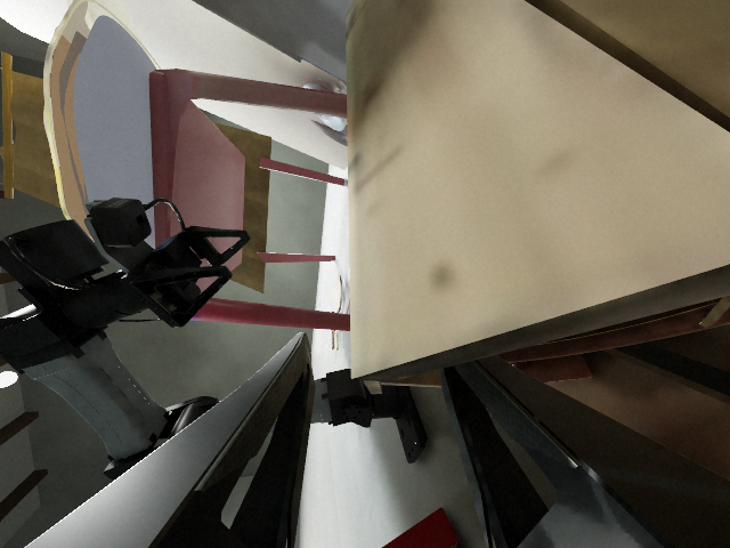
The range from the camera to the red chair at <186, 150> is 504 millimeters.
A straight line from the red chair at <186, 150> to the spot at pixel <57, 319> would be 385 millimeters long.
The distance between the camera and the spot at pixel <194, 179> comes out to 551 millimeters.
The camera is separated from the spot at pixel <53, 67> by 302 millimeters.
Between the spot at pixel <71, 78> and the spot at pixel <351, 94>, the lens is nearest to the spot at pixel <351, 94>.
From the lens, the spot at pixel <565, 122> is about 29 millimeters away.
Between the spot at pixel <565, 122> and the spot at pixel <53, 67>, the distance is 555 millimeters.
